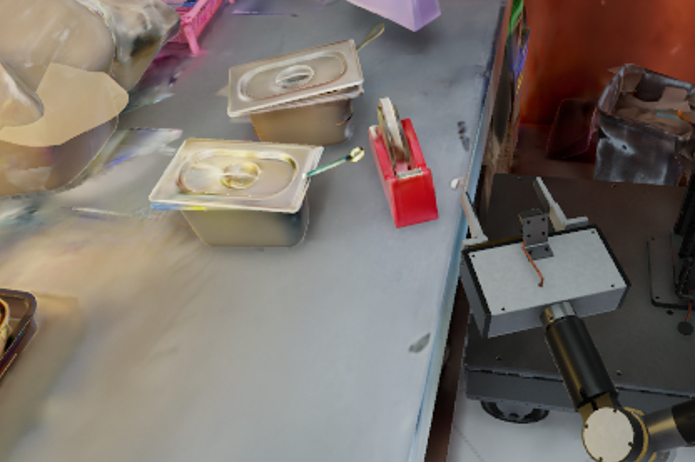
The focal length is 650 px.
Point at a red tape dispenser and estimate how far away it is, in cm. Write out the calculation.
Location: (401, 187)
Opposite edges: (380, 98), (421, 223)
Span in pixels = sqrt((421 - 380)**2 + (223 - 98)**2) = 132 px
Actual span ~ 16.7 cm
Distance from the camera = focal length * actual span / span in pixels = 650 * 16.7 / 132 = 82.2 cm
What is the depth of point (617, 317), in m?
1.20
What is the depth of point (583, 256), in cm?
66.6
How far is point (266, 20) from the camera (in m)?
1.19
